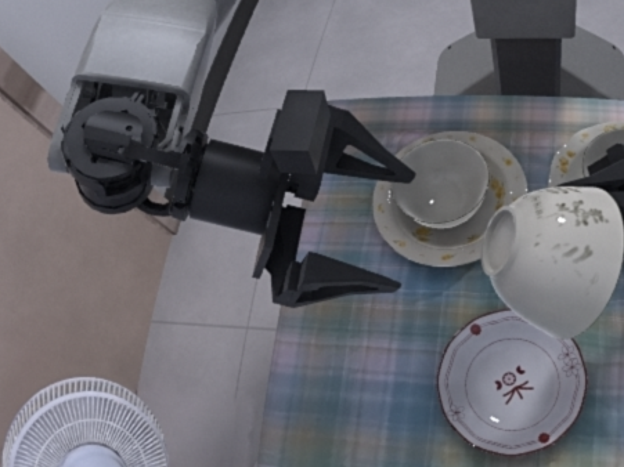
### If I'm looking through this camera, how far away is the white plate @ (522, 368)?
Roughly 0.657 m.

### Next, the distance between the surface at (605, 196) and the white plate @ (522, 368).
Roughly 0.329 m.

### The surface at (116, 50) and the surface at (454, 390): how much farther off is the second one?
Roughly 0.265 m.

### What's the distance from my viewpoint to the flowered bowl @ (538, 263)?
Roughly 0.382 m.

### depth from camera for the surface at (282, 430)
Roughly 0.746 m.

